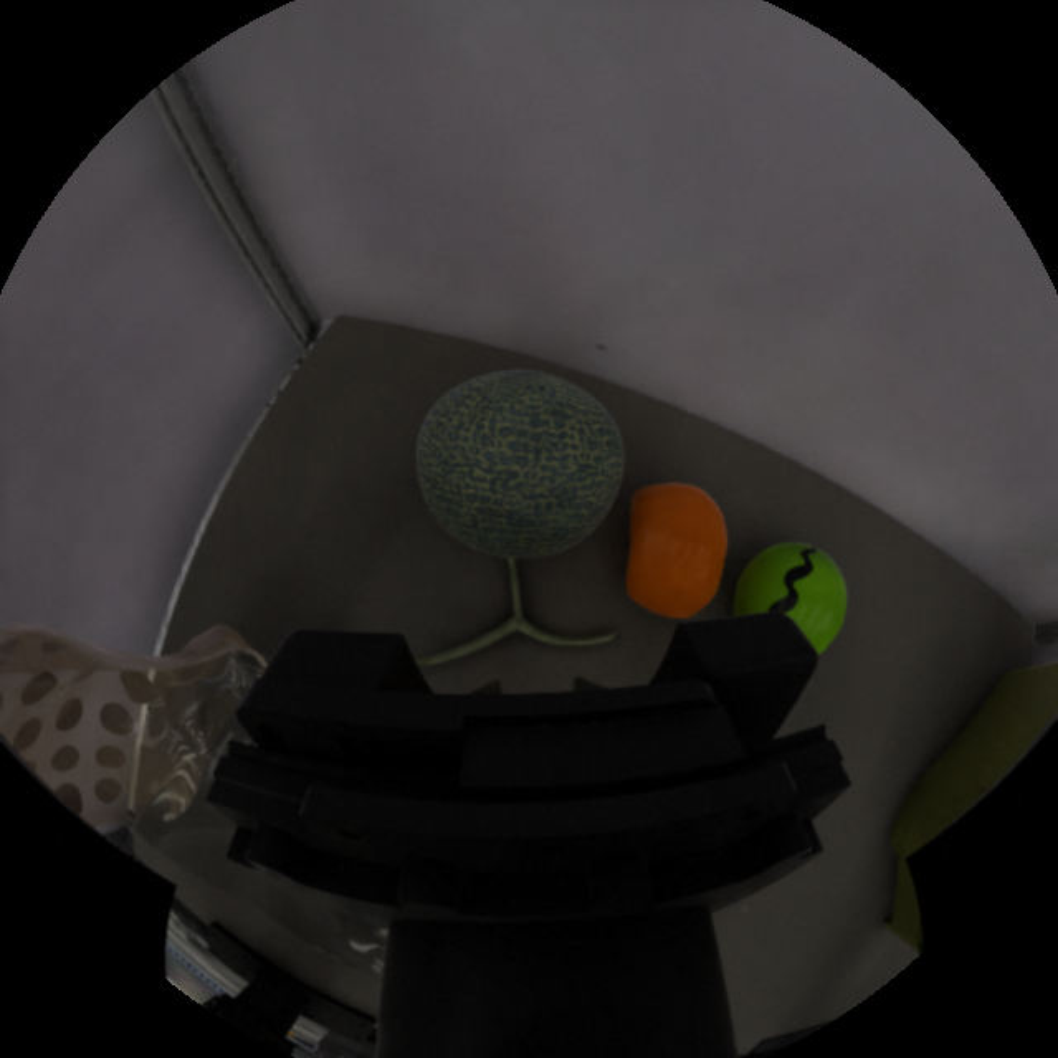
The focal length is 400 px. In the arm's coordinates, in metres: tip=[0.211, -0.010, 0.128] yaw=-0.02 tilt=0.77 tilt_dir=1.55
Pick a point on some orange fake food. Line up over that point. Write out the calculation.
Orange fake food: at (675, 586)
Where the gripper would land: (535, 670)
Error right in the picture ~ 0.083 m
Error up in the picture ~ 0.046 m
Picture right, in the arm's axes = (cos(yaw), sin(yaw)) = (cos(-0.02), sin(-0.02)) = (1.000, -0.020)
Picture up, in the arm's axes = (-sin(yaw), cos(yaw)) = (0.020, 1.000)
Move = error right * picture right + error up * picture up = 0.083 * (1.000, -0.020) + 0.046 * (0.020, 1.000) = (0.084, 0.044) m
Target = tip + move = (0.211, -0.010) + (0.084, 0.044) = (0.295, 0.034) m
Length of the move = sqrt(0.084**2 + 0.044**2) = 0.095 m
Lined up before moving (within 0.02 m)? 0.095 >= 0.02, so no
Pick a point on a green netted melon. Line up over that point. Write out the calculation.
Green netted melon: at (546, 457)
Where the gripper would land: (535, 670)
Error right in the picture ~ 0.008 m
Error up in the picture ~ 0.100 m
Picture right, in the arm's axes = (cos(yaw), sin(yaw)) = (cos(-0.02), sin(-0.02)) = (1.000, -0.020)
Picture up, in the arm's axes = (-sin(yaw), cos(yaw)) = (0.020, 1.000)
Move = error right * picture right + error up * picture up = 0.008 * (1.000, -0.020) + 0.100 * (0.020, 1.000) = (0.010, 0.100) m
Target = tip + move = (0.211, -0.010) + (0.010, 0.100) = (0.221, 0.090) m
Length of the move = sqrt(0.010**2 + 0.100**2) = 0.100 m
Lined up before moving (within 0.02 m)? 0.100 >= 0.02, so no
